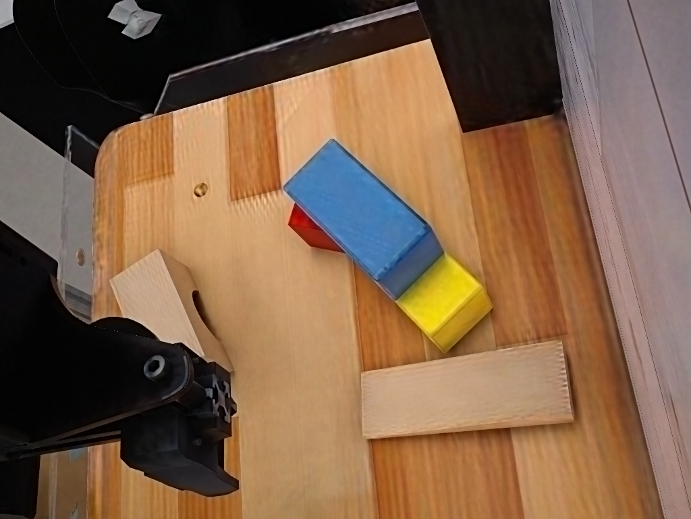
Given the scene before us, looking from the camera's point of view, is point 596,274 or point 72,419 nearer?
point 72,419

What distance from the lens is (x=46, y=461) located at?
812 mm

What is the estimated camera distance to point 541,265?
1.100ft

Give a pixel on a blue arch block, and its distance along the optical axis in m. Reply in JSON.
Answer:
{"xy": [341, 210], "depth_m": 0.308}

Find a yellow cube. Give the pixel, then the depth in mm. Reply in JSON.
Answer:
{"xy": [447, 297], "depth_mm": 313}

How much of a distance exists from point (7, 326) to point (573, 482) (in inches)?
8.72

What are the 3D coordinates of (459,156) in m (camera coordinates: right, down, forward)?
(0.053, -0.048, 0.365)

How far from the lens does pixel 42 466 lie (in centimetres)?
81.2

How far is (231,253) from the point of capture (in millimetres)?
388

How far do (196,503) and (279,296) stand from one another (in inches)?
3.94

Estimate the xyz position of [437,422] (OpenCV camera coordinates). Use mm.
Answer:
(37, 66, 317)

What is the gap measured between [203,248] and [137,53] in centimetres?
24.2

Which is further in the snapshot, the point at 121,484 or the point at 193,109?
the point at 193,109

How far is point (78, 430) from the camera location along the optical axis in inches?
6.59

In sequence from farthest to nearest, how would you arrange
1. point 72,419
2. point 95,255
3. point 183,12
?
point 183,12 > point 95,255 > point 72,419

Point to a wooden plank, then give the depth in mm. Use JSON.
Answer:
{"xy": [400, 399], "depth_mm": 328}

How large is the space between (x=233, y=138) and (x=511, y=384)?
0.198 meters

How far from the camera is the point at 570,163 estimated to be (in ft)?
1.137

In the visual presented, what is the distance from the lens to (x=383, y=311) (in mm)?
351

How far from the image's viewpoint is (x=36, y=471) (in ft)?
0.767
